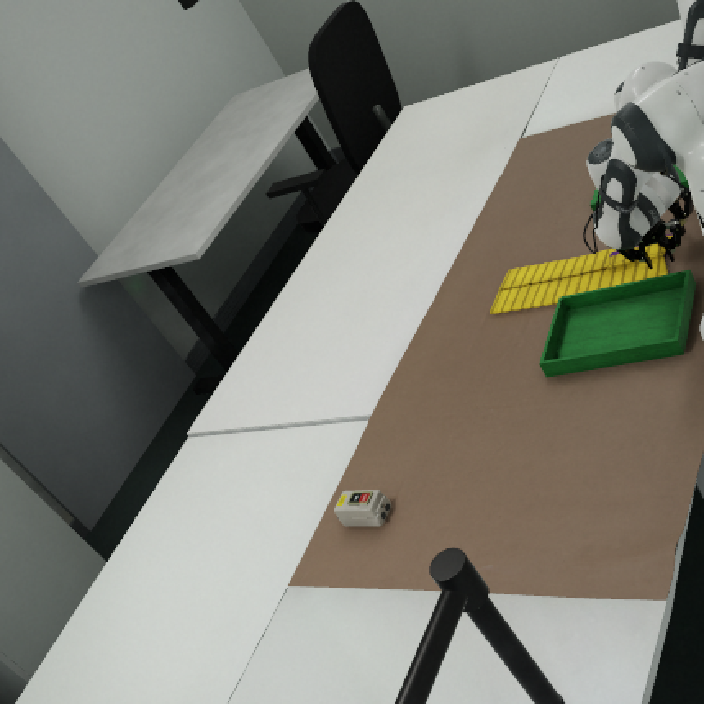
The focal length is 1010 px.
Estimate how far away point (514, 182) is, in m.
2.816
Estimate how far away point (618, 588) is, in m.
1.645
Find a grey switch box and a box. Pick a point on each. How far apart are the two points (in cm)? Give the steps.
Grey switch box: at (377, 505), depth: about 204.2 cm
Box: at (606, 311), depth: about 218.1 cm
Difference in the image plane: about 63.4 cm
Depth difference = 218.1 - 204.2 = 13.9 cm
Total distance = sqrt(difference in the image plane^2 + depth difference^2) = sqrt(63.4^2 + 13.9^2) = 64.9 cm
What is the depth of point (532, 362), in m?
2.189
